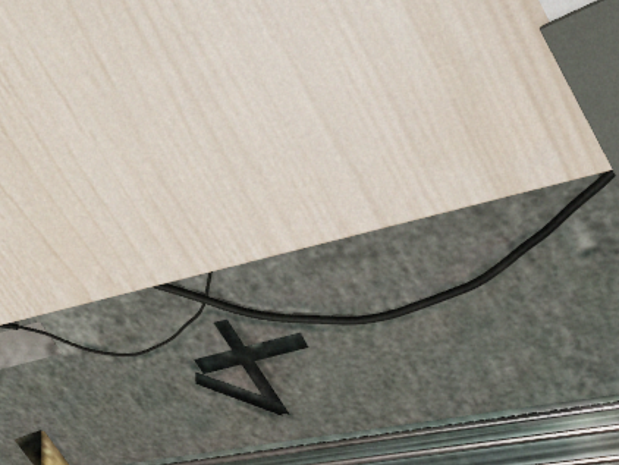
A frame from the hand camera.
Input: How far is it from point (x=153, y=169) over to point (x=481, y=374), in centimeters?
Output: That's roughly 86.8 cm.
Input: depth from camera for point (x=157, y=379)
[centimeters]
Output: I'd say 125.2 cm.
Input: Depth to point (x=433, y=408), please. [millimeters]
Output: Approximately 1158 mm.
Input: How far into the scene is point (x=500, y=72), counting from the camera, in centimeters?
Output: 24.6 cm from the camera.
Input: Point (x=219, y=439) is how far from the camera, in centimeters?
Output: It's roughly 127.9 cm from the lens.
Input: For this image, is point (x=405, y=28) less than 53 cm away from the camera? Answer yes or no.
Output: Yes
